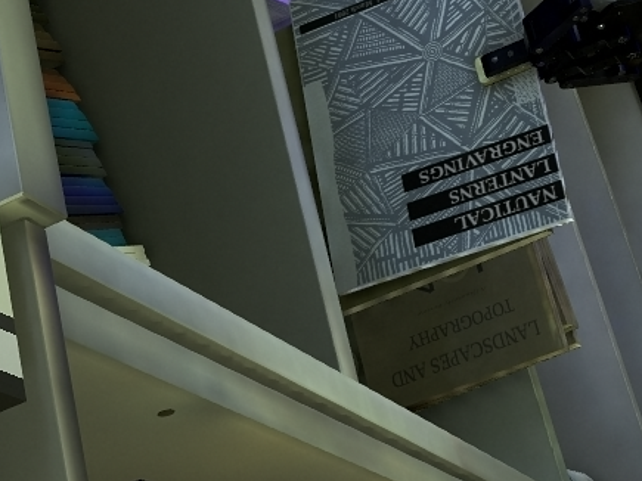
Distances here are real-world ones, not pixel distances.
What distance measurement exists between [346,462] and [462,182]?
431mm

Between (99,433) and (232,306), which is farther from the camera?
(232,306)

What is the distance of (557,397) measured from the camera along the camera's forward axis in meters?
1.636

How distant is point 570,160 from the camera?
2076 mm

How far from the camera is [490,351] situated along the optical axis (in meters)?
1.208

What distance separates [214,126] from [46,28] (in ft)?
0.513

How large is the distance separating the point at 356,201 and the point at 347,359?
270 millimetres

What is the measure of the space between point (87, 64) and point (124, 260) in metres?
0.465

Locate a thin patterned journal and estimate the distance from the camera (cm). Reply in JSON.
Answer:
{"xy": [393, 196], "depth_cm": 113.1}

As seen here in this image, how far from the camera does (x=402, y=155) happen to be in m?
1.138

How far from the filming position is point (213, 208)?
3.083 ft

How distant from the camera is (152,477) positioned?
666mm

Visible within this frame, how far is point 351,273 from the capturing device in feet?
3.694

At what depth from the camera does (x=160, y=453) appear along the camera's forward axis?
25.22 inches

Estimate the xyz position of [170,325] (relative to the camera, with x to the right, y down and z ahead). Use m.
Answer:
(-0.056, 0.031, 0.594)

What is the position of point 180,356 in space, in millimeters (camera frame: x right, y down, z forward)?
(-51, 42, 589)

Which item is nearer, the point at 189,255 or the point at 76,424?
the point at 76,424

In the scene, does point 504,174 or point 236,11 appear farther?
point 504,174
